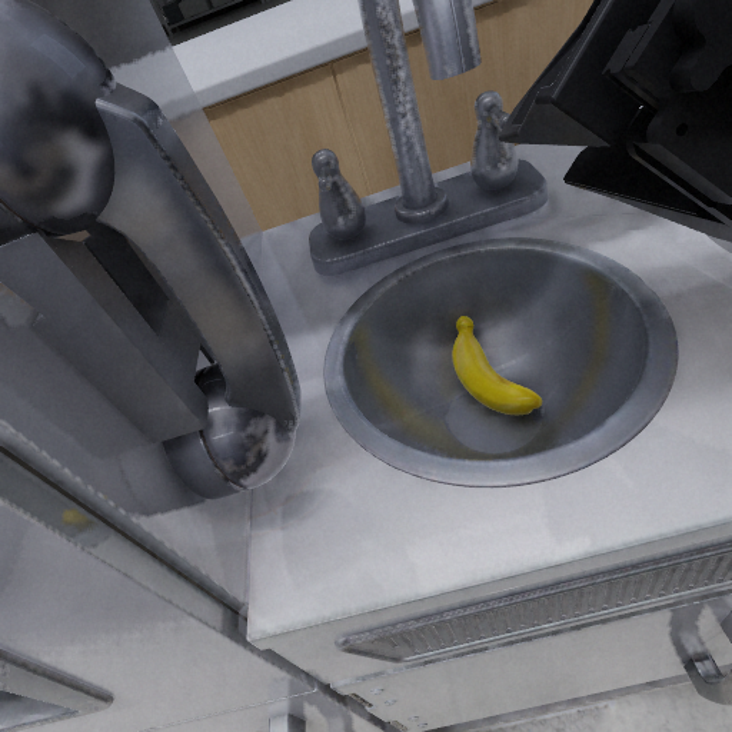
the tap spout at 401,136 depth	10.5 inches
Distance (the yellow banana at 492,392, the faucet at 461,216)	4.3 inches
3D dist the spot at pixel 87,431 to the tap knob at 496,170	10.1 inches
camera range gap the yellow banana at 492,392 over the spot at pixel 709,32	7.0 inches
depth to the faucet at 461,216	11.4 inches
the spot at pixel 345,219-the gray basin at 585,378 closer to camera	the gray basin at 585,378
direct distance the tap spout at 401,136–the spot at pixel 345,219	2.2 inches
